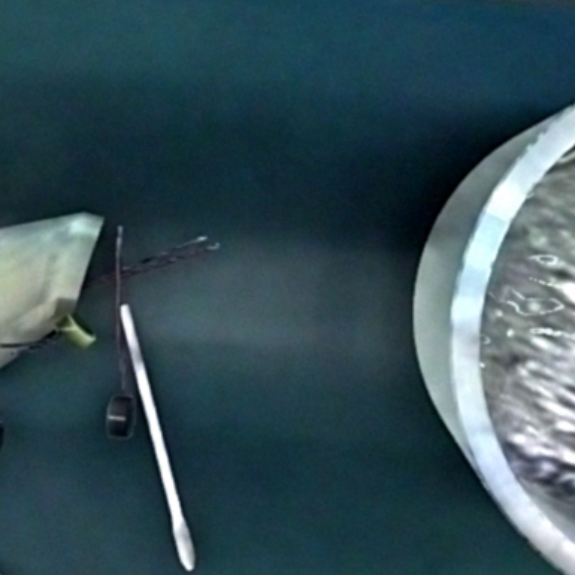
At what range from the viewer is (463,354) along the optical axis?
150mm

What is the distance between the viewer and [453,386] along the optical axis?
5.94 inches

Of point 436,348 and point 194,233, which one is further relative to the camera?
point 194,233

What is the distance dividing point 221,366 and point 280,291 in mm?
22

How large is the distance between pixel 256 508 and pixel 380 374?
42 mm

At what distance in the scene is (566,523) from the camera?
0.560 ft

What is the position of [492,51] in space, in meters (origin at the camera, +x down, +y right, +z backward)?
(-0.054, 0.046, -0.216)

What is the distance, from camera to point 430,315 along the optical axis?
17.6 centimetres

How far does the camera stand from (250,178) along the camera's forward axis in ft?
0.725

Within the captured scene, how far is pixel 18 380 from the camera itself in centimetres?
22.6

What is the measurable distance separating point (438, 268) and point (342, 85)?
0.063 m

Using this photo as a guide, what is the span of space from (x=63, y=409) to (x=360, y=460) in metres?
0.069

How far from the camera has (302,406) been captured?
0.220 metres

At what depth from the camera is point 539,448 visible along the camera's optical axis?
0.607ft

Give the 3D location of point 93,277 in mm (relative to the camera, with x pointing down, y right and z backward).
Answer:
(-2, -44, -224)

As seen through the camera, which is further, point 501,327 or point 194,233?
point 194,233
